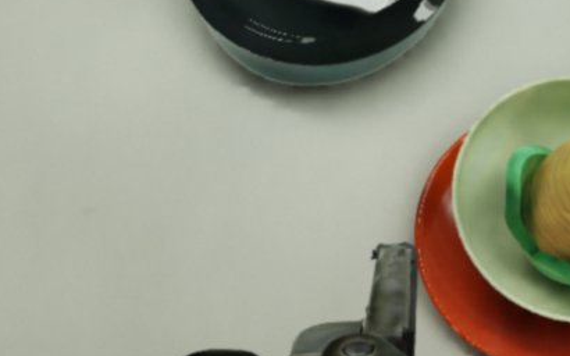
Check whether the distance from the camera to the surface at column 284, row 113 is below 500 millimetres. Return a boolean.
true
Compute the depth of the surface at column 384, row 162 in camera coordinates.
12.1 inches
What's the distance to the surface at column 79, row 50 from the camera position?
13.4 inches
